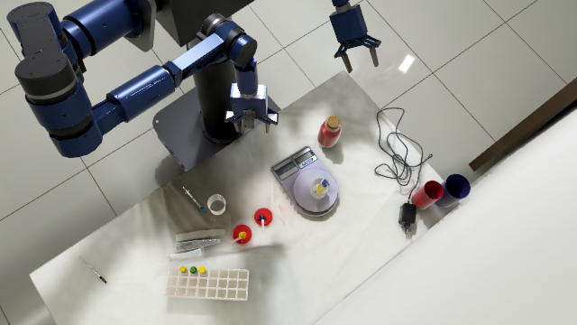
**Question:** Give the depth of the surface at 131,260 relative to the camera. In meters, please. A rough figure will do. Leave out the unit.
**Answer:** 1.4

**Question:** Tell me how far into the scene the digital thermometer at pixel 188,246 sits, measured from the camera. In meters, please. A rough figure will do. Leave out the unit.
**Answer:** 1.4

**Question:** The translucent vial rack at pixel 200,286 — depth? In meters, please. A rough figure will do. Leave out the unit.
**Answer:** 1.4

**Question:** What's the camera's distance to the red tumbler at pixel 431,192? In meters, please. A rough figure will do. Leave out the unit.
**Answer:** 1.5

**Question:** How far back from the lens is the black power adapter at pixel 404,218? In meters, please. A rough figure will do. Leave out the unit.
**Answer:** 1.5

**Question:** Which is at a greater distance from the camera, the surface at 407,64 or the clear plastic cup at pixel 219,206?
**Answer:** surface at 407,64

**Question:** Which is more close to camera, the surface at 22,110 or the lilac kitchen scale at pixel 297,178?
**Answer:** lilac kitchen scale at pixel 297,178

